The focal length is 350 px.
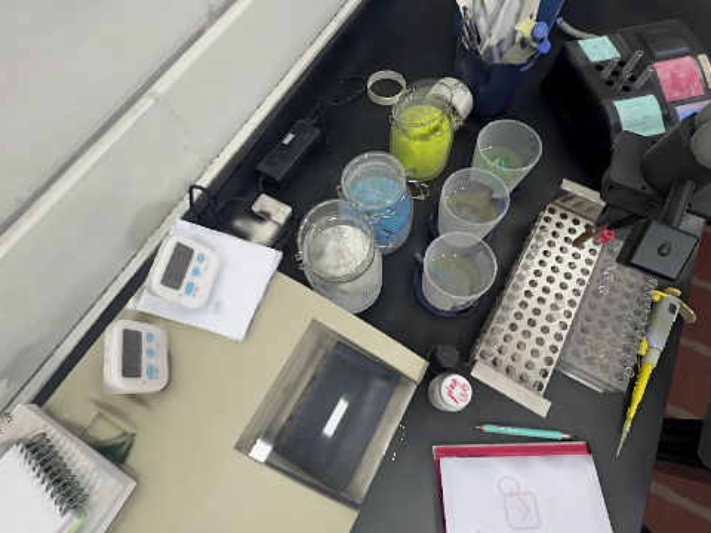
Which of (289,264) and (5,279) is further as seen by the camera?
(289,264)

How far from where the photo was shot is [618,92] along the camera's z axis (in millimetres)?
566

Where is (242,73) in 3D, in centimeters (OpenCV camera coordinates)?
(-17.8, -30.6, 55.9)

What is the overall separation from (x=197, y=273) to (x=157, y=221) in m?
0.238

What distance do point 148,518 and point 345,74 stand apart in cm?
78.7

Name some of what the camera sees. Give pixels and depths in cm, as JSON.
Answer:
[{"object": "paper sheet", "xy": [231, 316], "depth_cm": 37.4}, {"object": "white timer", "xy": [175, 277], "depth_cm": 34.8}, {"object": "spiral notebook", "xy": [9, 499], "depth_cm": 29.7}, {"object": "black power adapter", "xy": [276, 168], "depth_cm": 63.6}, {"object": "steel tube rack", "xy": [562, 216], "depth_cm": 54.7}, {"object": "cup", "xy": [465, 209], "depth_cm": 54.7}]

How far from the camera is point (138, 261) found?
554 mm

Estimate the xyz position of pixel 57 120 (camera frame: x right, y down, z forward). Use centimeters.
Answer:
(-30.6, -15.0, 37.4)

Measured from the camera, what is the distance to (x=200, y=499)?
323 millimetres

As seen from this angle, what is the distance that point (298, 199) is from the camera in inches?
25.29

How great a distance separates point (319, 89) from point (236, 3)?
252 mm

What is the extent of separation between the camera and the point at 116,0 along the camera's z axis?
371mm

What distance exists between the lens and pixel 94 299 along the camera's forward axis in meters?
0.510

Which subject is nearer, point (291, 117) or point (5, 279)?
point (5, 279)

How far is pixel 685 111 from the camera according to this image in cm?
56.5

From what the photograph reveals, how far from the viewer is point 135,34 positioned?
0.401 meters

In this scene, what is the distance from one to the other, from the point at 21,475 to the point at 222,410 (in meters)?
0.157

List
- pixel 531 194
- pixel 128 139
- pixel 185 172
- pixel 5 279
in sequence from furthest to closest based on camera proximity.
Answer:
pixel 531 194
pixel 185 172
pixel 128 139
pixel 5 279
